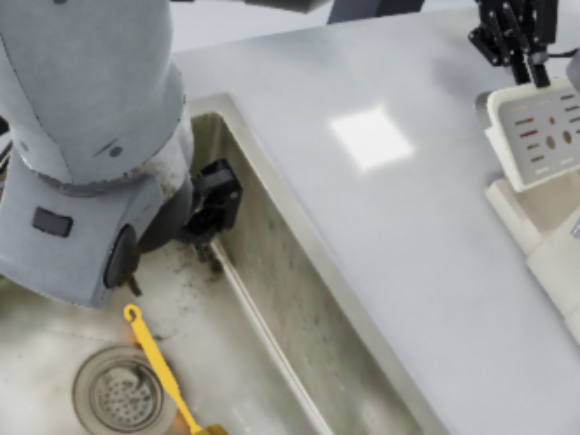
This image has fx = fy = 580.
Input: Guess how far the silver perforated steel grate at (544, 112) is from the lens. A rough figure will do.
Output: about 59cm
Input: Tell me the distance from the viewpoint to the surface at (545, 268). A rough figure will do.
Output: about 54cm
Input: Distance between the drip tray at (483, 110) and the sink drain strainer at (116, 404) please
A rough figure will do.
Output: about 50cm
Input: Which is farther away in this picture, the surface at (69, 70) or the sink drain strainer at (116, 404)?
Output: the sink drain strainer at (116, 404)
